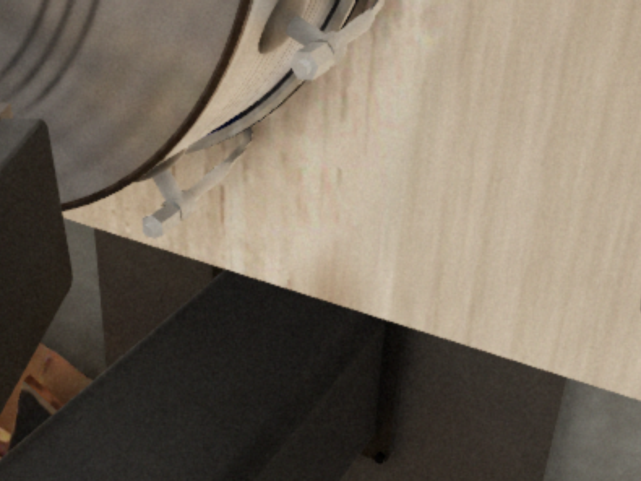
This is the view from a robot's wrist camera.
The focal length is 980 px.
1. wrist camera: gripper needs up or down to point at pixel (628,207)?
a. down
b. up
a
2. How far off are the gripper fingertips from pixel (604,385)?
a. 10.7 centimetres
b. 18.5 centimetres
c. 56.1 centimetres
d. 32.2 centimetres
d
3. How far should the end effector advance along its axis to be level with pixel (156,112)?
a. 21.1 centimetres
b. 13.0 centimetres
a
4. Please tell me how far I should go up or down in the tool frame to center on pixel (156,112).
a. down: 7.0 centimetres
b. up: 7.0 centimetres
a
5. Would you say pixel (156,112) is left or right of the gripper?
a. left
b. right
a
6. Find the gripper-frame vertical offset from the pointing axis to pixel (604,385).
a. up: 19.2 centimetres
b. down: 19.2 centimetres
b
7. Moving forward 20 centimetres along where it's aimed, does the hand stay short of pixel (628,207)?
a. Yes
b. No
a
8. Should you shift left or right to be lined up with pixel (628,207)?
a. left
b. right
b
